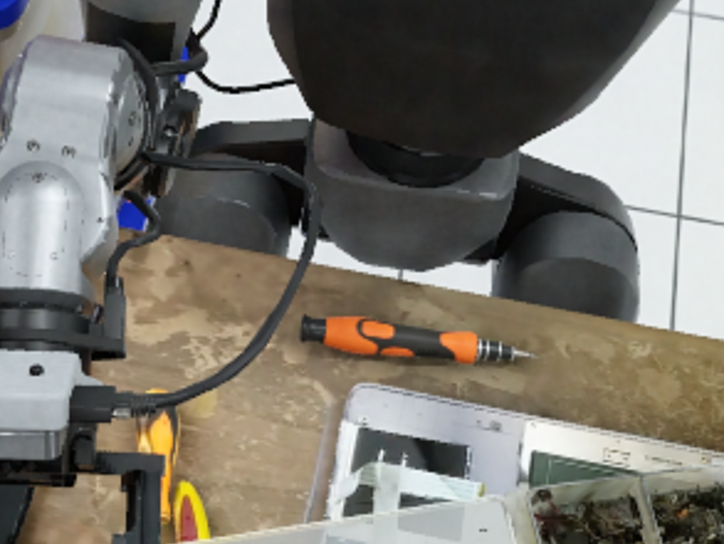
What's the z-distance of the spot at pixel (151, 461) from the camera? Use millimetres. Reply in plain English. Its depth is about 699 mm.
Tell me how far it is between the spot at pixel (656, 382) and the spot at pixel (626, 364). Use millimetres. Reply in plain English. About 19 mm, straight-line.
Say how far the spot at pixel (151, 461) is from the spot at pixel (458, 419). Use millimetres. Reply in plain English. Roughly 260 mm.
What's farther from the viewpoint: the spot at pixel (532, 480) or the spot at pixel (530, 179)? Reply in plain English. Probably the spot at pixel (530, 179).
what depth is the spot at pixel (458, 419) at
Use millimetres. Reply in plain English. The depth is 917 mm.
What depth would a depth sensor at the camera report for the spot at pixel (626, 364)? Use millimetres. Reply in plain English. That's 956 mm.
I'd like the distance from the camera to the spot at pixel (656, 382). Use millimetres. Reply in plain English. 952 mm from the camera.
